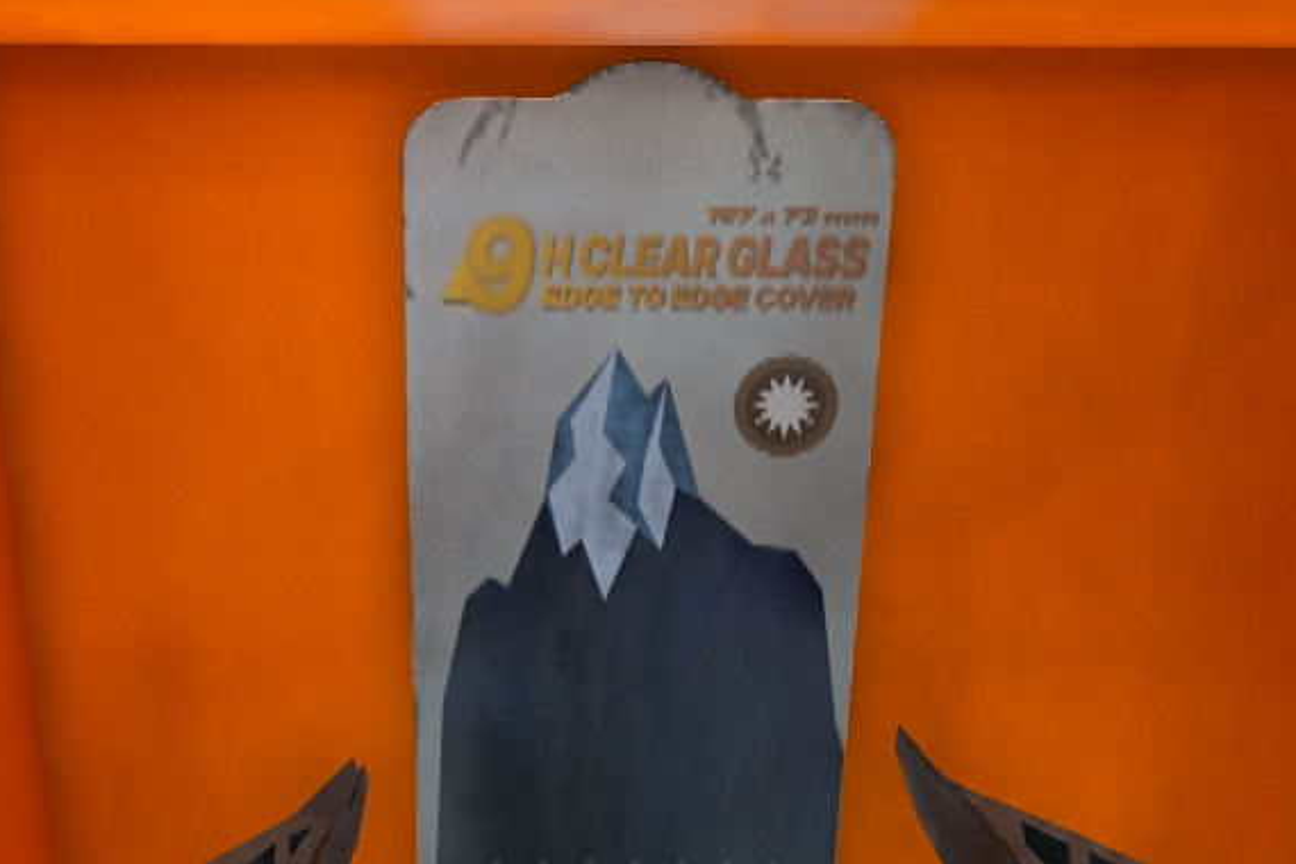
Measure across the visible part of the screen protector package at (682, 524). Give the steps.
Real size ~ 7.4 cm
Edges: (409, 523), (863, 526)
Size in the image = sqrt((863 - 409)**2 + (526 - 523)**2) = 454 px
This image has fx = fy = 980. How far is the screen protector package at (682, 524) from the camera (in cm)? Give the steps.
Depth = focal length * real size / size in the image = 980 * 7.4 / 454 = 16.0 cm
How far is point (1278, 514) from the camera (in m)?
0.162
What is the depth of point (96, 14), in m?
0.103
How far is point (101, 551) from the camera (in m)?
0.164
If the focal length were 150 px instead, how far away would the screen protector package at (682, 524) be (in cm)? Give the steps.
Depth = focal length * real size / size in the image = 150 * 7.4 / 454 = 2.4 cm
